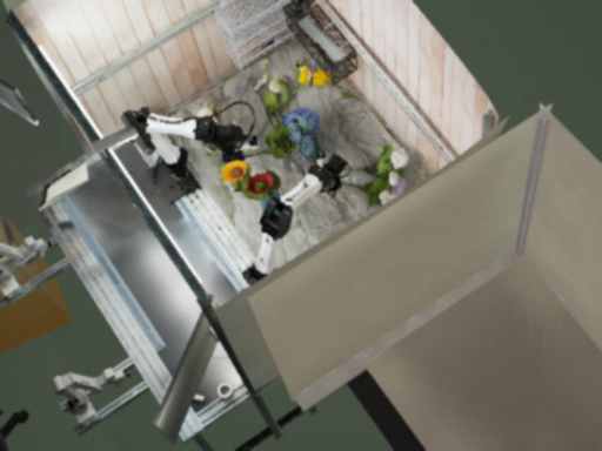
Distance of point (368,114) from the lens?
4.45 meters

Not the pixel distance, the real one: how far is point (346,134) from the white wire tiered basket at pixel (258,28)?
0.56 meters

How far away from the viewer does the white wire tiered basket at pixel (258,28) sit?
4.49 meters

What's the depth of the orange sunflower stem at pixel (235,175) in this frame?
3.93 meters

